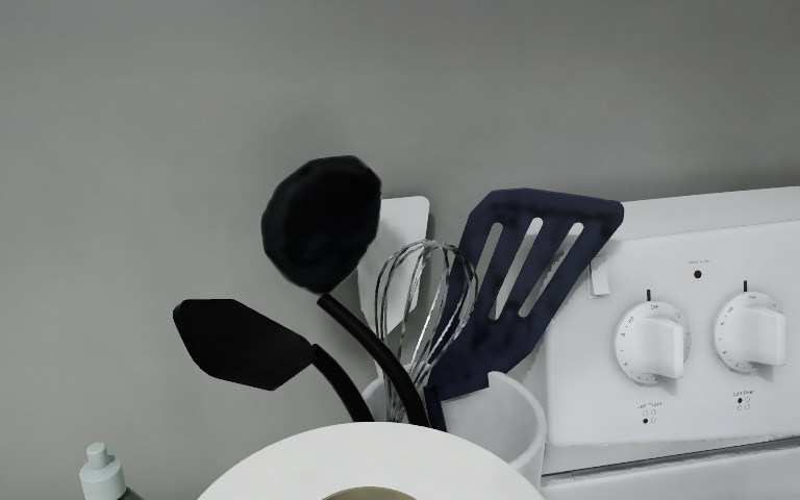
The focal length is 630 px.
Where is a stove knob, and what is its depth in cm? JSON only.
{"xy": [753, 319], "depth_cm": 41.6}
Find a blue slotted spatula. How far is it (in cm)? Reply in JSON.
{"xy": [449, 381], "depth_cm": 42.4}
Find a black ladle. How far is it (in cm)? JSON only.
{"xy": [341, 215], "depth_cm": 36.0}
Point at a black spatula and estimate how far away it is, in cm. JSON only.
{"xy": [235, 339], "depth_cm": 27.2}
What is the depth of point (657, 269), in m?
0.415
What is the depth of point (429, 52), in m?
0.436
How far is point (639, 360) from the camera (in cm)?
40.9
